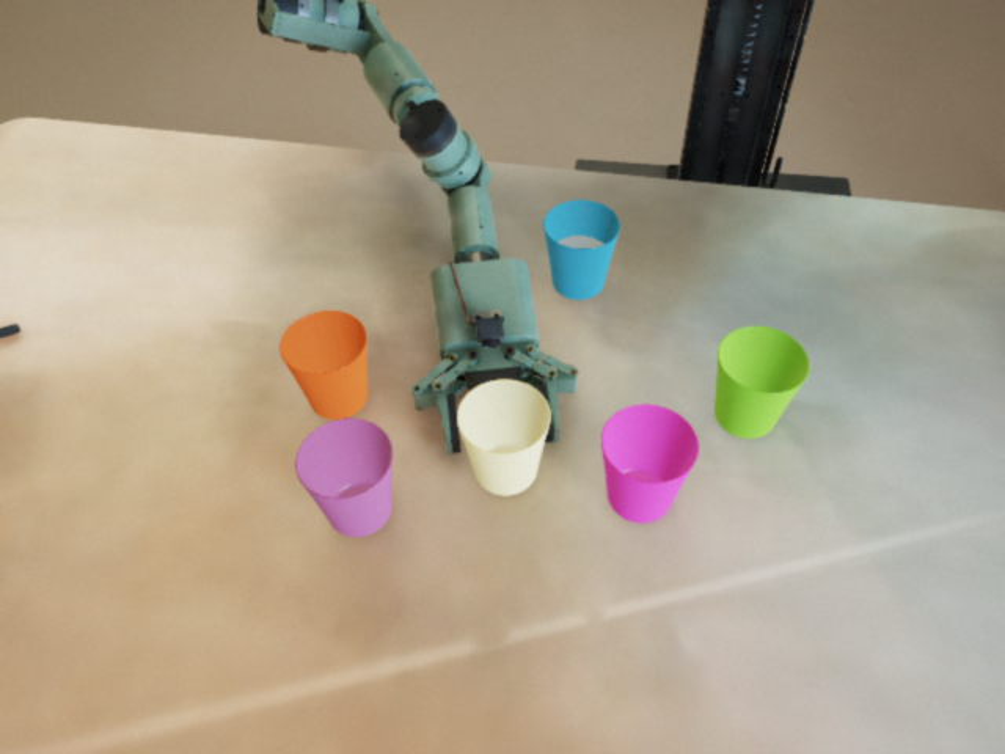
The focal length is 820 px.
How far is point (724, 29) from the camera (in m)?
1.269
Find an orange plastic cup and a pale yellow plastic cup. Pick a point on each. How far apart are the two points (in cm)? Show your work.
Orange plastic cup: at (325, 369), depth ≈ 80.6 cm
Pale yellow plastic cup: at (500, 407), depth ≈ 72.5 cm
Difference across the image ≈ 17.6 cm
Depth difference = 80.6 - 72.5 = 8.1 cm
Distance = √(difference across the image² + depth difference²) = √(17.6² + 8.1²) = 19.4 cm
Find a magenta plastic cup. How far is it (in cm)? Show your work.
Position in the image: (646, 446)
Edges: (650, 405), (650, 521)
Size in the image = 521 - 405 = 116 px
Physical size ≈ 9.8 cm
Depth = focal length × physical size / size in the image = 820 × 9.8 / 116 = 69.3 cm
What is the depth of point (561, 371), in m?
0.753
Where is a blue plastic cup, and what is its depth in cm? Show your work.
Position in the image: (570, 250)
Edges: (581, 199), (581, 300)
Size in the image = 300 - 199 = 101 px
Physical size ≈ 10.5 cm
Depth = focal length × physical size / size in the image = 820 × 10.5 / 101 = 85.2 cm
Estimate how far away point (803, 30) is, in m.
1.295
